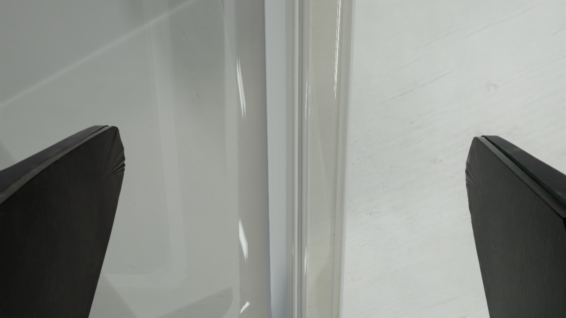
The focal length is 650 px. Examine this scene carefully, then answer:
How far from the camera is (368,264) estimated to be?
0.275 meters

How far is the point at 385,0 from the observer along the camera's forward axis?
22.7 cm

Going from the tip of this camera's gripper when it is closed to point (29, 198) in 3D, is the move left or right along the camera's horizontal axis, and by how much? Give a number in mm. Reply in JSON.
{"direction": "left", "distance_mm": 41}

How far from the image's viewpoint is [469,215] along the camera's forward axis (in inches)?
10.35

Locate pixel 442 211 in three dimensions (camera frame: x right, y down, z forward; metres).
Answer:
(0.064, 0.021, 0.263)

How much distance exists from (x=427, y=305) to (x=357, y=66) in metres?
0.114

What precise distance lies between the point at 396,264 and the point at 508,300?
0.152 meters

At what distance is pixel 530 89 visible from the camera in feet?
0.785

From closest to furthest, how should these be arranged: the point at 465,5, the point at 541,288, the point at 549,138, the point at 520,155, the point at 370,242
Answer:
1. the point at 541,288
2. the point at 520,155
3. the point at 465,5
4. the point at 549,138
5. the point at 370,242

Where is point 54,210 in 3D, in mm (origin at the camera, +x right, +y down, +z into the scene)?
(-41, 9, 115)

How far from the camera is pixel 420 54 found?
23.5 cm

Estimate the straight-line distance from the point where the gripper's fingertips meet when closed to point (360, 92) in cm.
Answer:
10.4

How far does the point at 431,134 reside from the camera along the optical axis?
0.248m

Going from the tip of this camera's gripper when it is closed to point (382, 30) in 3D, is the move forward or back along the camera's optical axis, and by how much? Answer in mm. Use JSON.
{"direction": "forward", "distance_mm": 89}

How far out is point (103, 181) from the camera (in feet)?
0.467

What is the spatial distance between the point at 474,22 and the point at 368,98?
46 mm

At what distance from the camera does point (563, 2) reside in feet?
0.739

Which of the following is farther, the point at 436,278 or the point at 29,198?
the point at 436,278

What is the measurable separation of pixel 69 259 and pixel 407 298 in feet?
0.619

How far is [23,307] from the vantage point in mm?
105

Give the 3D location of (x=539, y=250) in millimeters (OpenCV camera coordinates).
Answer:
(42, 15, 106)

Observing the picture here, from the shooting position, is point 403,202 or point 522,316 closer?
point 522,316

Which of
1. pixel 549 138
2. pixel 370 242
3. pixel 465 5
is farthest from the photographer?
pixel 370 242

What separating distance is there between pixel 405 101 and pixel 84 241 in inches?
5.74

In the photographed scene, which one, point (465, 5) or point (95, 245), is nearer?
point (95, 245)

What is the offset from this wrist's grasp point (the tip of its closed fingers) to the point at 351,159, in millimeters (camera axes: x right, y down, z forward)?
(27, 8, 111)

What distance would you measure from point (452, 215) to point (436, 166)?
0.077 ft
